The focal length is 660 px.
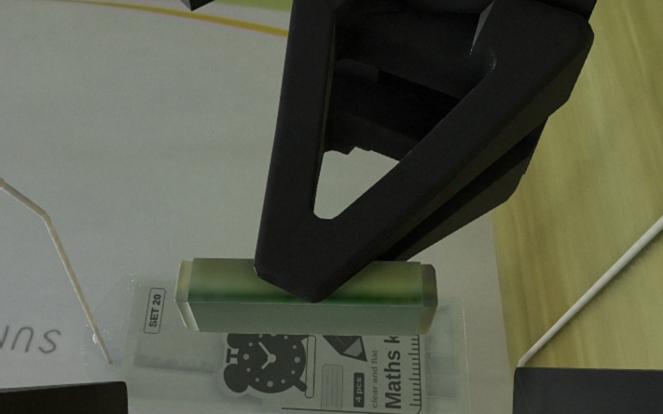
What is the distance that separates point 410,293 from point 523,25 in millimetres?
59

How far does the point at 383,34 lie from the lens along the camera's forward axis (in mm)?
147

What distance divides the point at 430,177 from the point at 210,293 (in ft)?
0.16

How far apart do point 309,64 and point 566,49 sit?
5.2cm

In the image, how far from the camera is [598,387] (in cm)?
9.1

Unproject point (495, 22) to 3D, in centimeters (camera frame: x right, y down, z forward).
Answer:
(3.4, -3.8, 13.7)

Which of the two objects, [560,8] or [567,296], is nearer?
[560,8]

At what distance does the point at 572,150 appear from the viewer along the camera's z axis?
416 mm

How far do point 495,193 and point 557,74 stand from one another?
0.143 feet

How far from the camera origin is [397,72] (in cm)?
15.3

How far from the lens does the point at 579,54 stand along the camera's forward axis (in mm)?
134

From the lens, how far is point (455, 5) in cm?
14.4

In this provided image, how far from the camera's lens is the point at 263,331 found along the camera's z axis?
0.447ft

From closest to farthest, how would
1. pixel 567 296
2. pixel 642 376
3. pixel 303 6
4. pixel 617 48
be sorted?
pixel 642 376 → pixel 303 6 → pixel 617 48 → pixel 567 296

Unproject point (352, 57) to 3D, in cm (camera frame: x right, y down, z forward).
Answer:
(0.5, -3.5, 15.7)

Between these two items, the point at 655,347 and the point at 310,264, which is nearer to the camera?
the point at 310,264

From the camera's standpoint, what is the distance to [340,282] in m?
0.12

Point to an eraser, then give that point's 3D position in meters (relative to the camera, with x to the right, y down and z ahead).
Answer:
(200, 306), at (-0.025, 0.019, 0.127)
